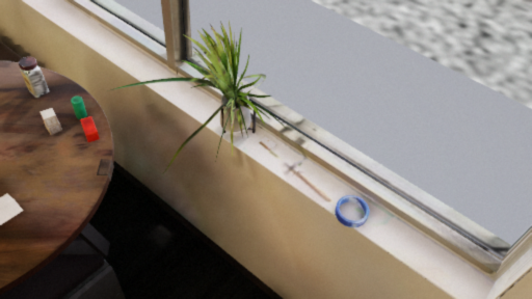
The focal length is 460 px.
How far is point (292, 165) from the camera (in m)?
1.433
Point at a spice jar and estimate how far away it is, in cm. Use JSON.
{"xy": [32, 81], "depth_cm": 122.2}
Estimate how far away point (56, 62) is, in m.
2.088
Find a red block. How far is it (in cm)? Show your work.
Pixel: (88, 131)
Edges: (86, 117), (93, 141)
Apparent span = sqrt((93 - 86)**2 + (141 - 117)**2) = 25 px
Actual span ~ 6.6 cm
Distance = focal length * actual span / apparent span = 460 * 6.6 / 25 = 121.4 cm
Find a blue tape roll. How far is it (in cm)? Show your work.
Pixel: (358, 224)
Edges: (335, 205), (367, 216)
Apparent span = sqrt((367 - 335)**2 + (216 - 205)**2) = 34 px
Actual span ~ 9.7 cm
Distance = focal length * actual span / apparent span = 460 * 9.7 / 34 = 131.2 cm
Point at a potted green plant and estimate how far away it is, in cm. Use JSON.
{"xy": [237, 121], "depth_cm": 142.7}
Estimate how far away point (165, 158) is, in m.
1.900
